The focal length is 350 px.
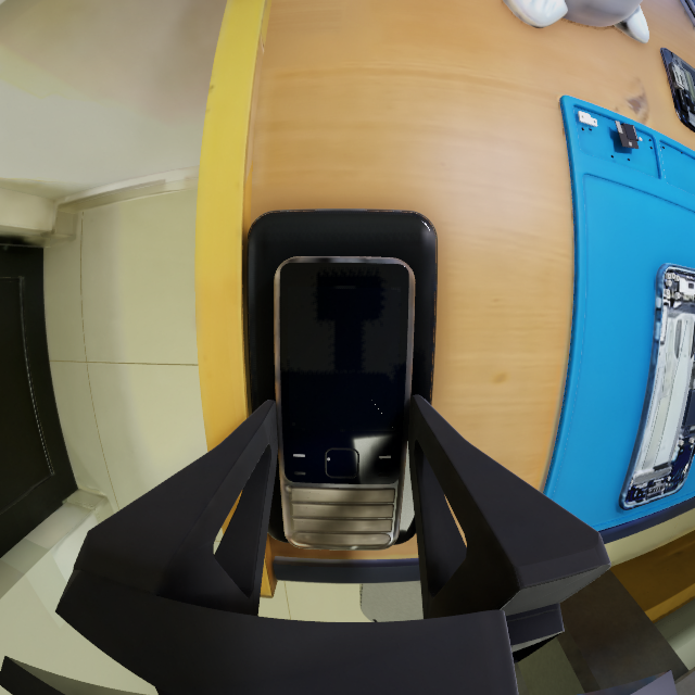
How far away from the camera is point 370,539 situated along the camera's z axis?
0.119 meters

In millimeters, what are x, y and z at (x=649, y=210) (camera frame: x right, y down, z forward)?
(151, -68, 118)

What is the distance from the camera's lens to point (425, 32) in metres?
0.110

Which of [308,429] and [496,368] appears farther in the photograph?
[496,368]

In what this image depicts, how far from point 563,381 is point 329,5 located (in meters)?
0.206

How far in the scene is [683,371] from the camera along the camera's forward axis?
0.129m

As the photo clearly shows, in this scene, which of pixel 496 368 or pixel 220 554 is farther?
pixel 496 368

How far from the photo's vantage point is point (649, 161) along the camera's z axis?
11.5 centimetres

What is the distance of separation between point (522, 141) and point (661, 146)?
100mm

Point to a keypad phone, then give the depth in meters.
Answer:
(330, 439), 0.112 meters

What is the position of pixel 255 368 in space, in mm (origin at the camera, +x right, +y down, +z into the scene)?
(-34, 8, 127)

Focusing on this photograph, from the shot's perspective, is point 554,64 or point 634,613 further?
point 634,613

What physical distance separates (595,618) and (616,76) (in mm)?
459

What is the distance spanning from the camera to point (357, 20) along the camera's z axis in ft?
0.358

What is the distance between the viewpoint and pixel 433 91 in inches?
4.56

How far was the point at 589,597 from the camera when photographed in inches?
9.88

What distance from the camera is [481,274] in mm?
129

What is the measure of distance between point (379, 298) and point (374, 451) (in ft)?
0.165
